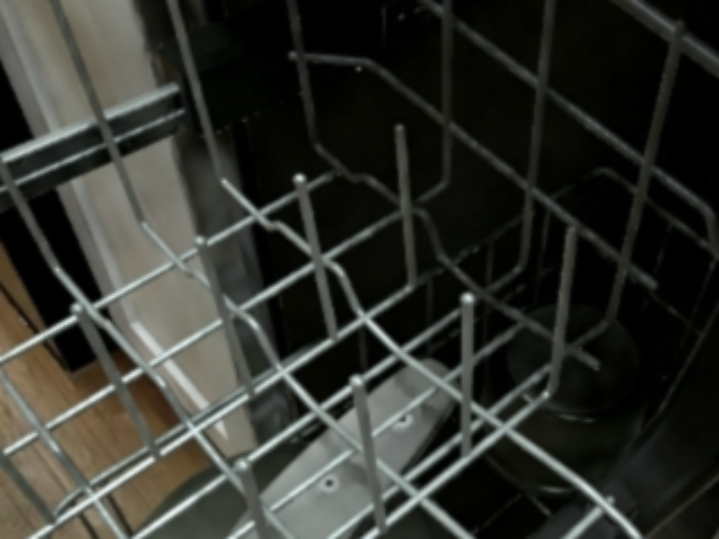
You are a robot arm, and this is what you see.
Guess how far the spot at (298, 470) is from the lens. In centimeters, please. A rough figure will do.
39 cm
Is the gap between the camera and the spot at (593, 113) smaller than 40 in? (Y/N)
Y
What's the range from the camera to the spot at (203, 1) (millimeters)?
431 mm
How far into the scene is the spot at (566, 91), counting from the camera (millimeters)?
663 mm
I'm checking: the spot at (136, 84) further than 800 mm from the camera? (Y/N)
N
